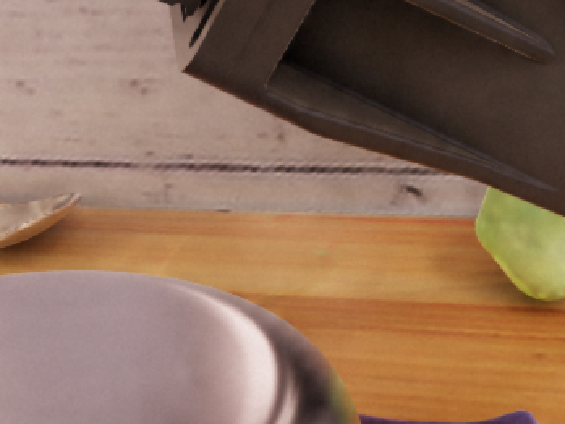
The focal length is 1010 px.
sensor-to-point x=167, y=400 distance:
100 mm.
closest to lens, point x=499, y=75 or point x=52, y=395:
Point x=52, y=395.
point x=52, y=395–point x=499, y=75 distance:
91 mm.
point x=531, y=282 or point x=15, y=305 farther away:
Point x=531, y=282.
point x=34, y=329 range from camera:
120 mm.
